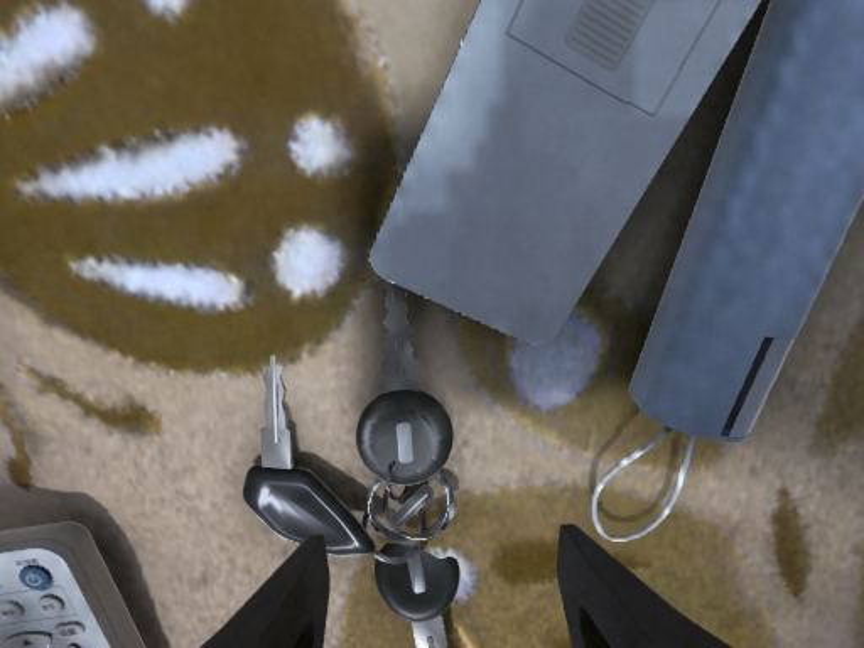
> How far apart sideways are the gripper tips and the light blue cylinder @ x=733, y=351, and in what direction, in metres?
right 0.068
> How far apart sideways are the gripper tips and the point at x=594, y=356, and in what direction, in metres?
right 0.047
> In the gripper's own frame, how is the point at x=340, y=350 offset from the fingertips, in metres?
left 0.028, up 0.026, forward 0.048
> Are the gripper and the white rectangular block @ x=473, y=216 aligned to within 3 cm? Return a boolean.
False
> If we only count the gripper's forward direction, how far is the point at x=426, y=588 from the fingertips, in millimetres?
42
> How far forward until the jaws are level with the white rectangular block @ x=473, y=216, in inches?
1.1
